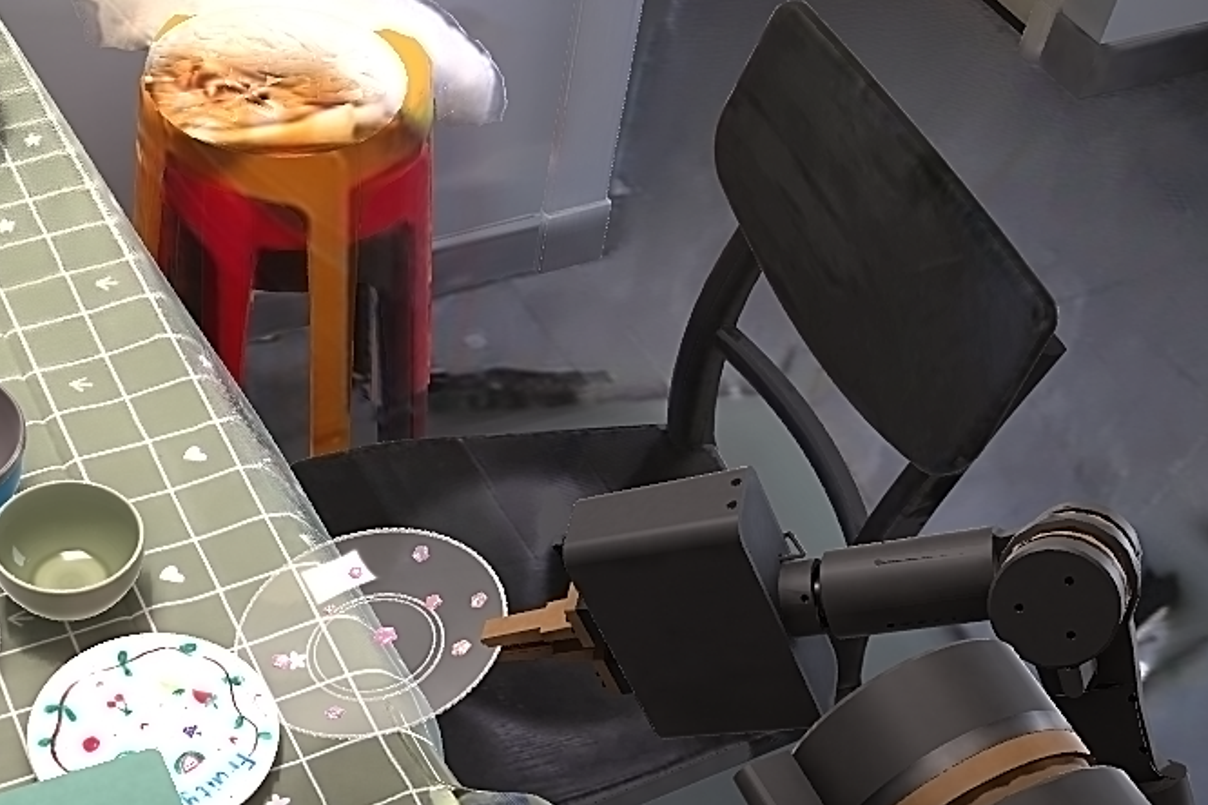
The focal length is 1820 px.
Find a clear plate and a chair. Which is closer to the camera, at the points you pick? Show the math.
Clear plate: pixel (399, 604), depth ≈ 97.7 cm
Chair: pixel (851, 251), depth ≈ 137.5 cm
Compare the depths: 97.7 < 137.5
Answer: clear plate
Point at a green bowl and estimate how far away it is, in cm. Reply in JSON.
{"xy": [80, 532], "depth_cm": 113.4}
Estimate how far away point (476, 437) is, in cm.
167.3
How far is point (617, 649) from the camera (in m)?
0.883
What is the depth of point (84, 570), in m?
1.126
